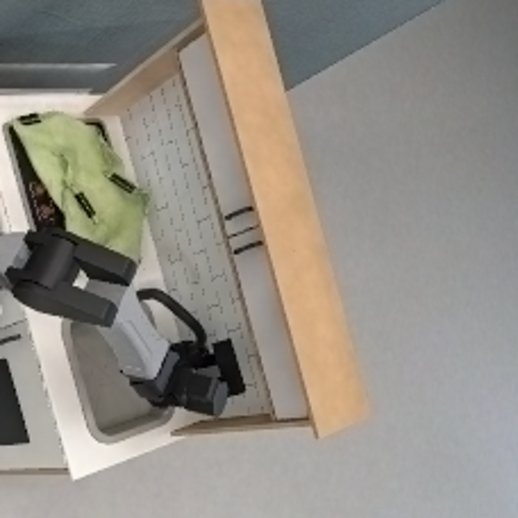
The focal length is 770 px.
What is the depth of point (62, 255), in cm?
93.3
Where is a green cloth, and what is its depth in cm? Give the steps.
Pixel: (64, 155)
Edges: (31, 113), (140, 254)
Apparent size = √((140 - 31)² + (254 - 113)²) = 178 px
Physical size ≈ 30.4 cm
Depth = focal length · physical size / apparent size = 770 · 30.4 / 178 = 131.5 cm
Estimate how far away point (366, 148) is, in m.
2.727
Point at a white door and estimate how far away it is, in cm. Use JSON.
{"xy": [19, 398], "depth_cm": 137.7}
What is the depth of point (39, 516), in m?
1.776
